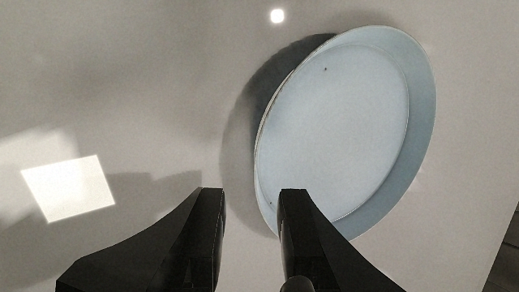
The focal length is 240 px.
From the current fingertip position, the surface at x=265, y=219 is reached by moving 10mm right, 37mm down and 37mm forward.
From the current fingertip position, the surface at x=259, y=157 is reached by moving 6mm right, 2mm up and 55mm forward.
From the current fingertip position, the surface at x=360, y=130 is reached by moving 94mm right, 9mm up and 92mm forward.
